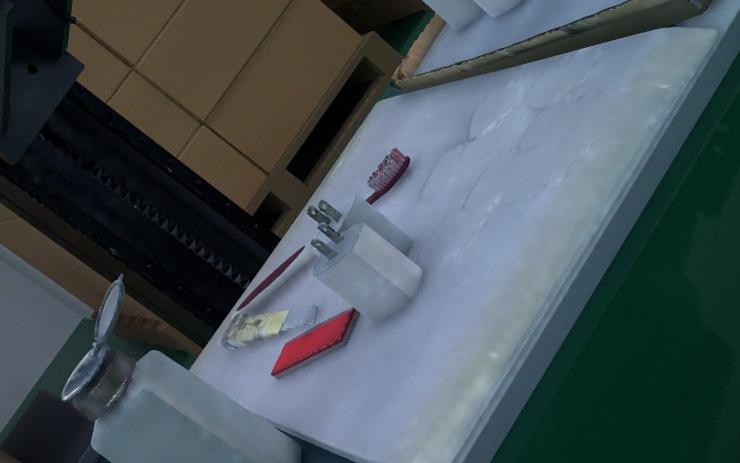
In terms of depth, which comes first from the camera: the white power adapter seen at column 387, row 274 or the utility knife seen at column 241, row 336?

the white power adapter

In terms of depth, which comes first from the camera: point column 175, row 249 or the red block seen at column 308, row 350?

the red block seen at column 308, row 350

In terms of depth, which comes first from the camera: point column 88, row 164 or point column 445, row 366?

point column 445, row 366

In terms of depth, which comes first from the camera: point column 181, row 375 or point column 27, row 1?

point column 181, row 375

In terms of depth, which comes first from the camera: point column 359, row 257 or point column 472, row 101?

point column 359, row 257

